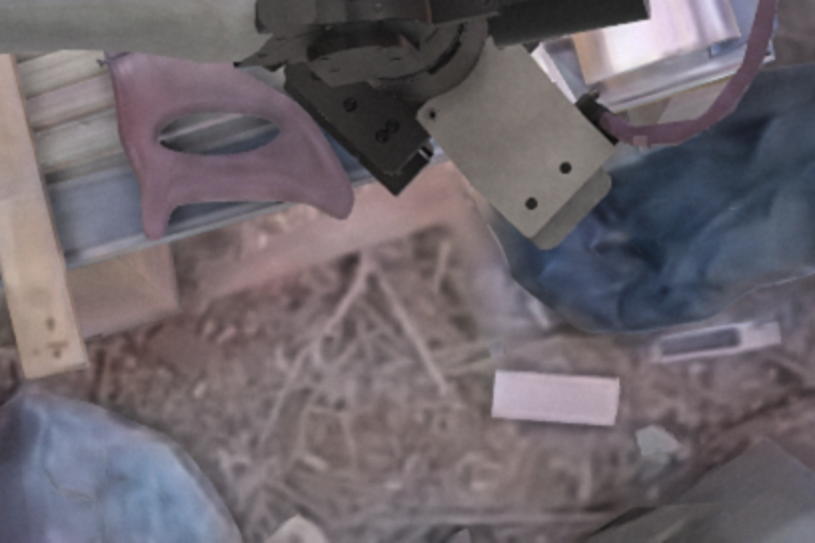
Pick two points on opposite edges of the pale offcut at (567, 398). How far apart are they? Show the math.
True size ≈ 7.6 cm
Edge pixels: (493, 393), (618, 402)
Size in pixels = √((618 - 493)² + (402 - 393)²) = 125 px
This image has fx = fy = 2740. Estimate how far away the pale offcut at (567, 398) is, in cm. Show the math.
Depth = focal length × true size / size in pixels = 2740 × 7.6 / 125 = 166.6 cm
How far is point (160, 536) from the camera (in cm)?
161.2
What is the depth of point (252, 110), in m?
1.309
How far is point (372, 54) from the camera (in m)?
0.957
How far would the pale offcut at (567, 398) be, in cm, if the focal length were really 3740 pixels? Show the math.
Depth = focal length × true size / size in pixels = 3740 × 7.6 / 125 = 227.4 cm
